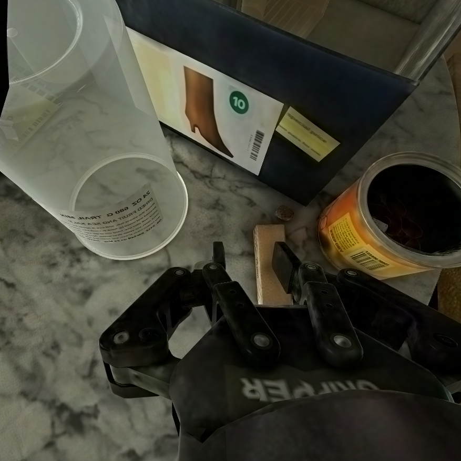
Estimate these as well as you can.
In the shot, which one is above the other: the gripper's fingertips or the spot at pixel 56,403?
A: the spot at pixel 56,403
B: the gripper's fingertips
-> B: the gripper's fingertips
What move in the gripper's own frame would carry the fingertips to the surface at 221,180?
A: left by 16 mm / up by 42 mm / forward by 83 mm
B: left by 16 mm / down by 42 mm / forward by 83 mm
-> A: left by 16 mm / up by 42 mm / forward by 83 mm
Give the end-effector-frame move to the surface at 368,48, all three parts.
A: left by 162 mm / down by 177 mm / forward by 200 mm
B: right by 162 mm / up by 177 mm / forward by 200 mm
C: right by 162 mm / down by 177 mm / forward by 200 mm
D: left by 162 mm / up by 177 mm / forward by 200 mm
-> B: right by 162 mm / up by 177 mm / forward by 200 mm
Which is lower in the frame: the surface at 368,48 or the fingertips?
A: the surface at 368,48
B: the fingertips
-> B: the fingertips
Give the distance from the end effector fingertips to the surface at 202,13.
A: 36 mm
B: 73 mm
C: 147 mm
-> C: 147 mm
